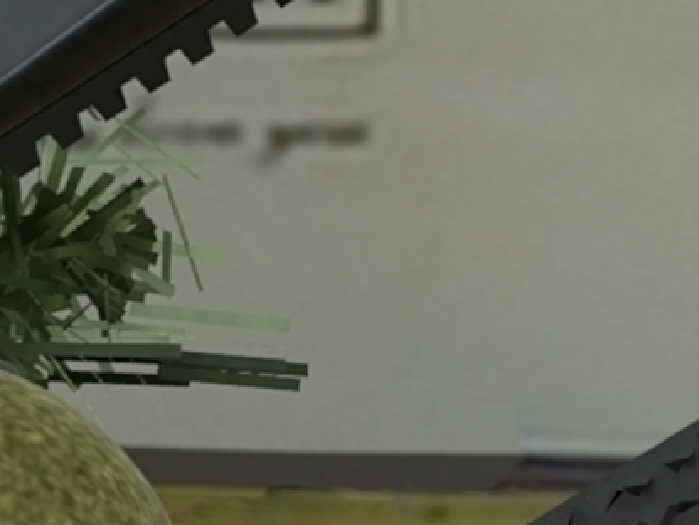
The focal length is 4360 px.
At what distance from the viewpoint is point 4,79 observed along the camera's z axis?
326 millimetres

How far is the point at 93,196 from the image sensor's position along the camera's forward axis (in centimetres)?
60.6

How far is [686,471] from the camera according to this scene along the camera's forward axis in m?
0.391

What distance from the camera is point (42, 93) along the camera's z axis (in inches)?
12.89
